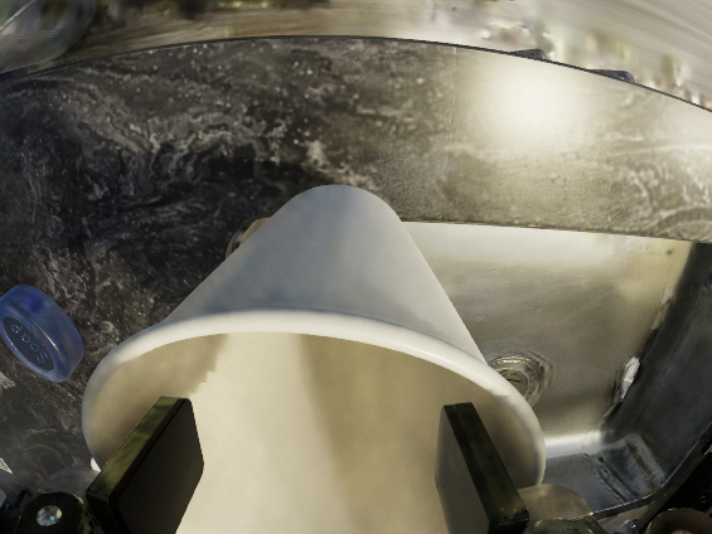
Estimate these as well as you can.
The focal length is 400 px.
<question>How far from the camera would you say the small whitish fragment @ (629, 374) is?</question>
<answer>about 43.8 centimetres</answer>
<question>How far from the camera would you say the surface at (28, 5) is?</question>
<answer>about 35.7 centimetres</answer>
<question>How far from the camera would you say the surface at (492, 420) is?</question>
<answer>about 7.9 centimetres</answer>
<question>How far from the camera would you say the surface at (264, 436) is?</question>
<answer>about 11.3 centimetres</answer>
